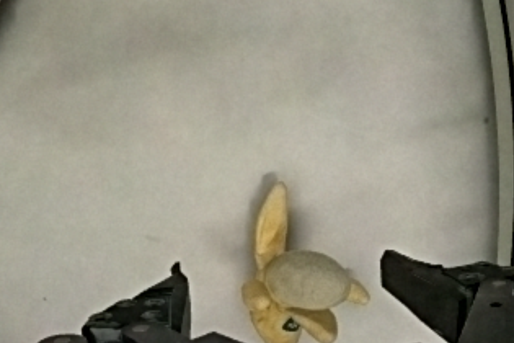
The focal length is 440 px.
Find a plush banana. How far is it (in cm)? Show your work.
Pixel: (278, 299)
Opposite edges: (254, 236), (335, 341)
Size in the image = sqrt((335 - 254)^2 + (341 - 236)^2) = 133 px
True size: about 8.9 cm
Depth = focal length * true size / size in the image = 440 * 8.9 / 133 = 29.4 cm
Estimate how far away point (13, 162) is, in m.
0.302
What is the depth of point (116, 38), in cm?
26.9
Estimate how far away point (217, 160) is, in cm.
30.1
